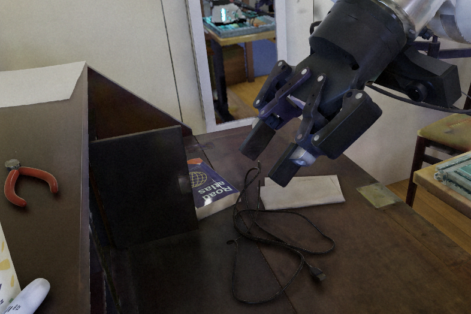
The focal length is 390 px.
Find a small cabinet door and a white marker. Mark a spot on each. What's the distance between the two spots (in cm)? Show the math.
Small cabinet door: pixel (123, 174), depth ≈ 66.4 cm
White marker: pixel (23, 304), depth ≈ 29.3 cm
Gap across the image ≈ 8.7 cm
Depth gap = 66.4 - 29.3 = 37.1 cm
Distance = sqrt(gap across the image^2 + depth gap^2) = sqrt(8.7^2 + 37.1^2) = 38.1 cm
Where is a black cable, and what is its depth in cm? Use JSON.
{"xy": [315, 271], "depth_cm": 63.9}
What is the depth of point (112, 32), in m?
1.38
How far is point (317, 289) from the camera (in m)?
0.62
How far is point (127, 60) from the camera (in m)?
1.44
